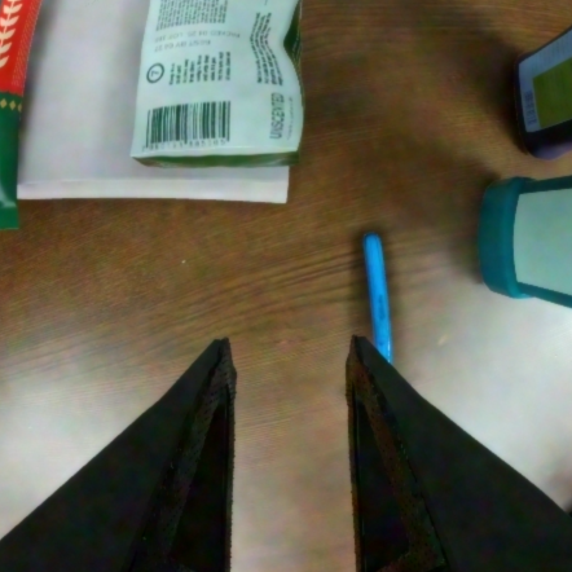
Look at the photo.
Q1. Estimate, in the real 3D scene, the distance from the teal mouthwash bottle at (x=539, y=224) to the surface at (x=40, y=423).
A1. ~0.383 m

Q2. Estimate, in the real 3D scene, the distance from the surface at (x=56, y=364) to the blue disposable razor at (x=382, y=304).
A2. ~0.240 m

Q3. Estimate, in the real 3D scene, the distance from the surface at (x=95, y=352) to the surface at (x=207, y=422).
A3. ~0.209 m

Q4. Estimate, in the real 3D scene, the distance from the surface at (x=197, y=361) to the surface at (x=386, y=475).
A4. ~0.053 m

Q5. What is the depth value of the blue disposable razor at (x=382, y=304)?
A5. It's 0.211 m away.

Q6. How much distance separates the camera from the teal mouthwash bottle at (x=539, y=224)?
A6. Looks like 0.156 m.

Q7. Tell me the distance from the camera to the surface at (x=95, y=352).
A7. Maybe 0.231 m.

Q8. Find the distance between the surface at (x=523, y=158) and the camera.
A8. Looks like 0.212 m.

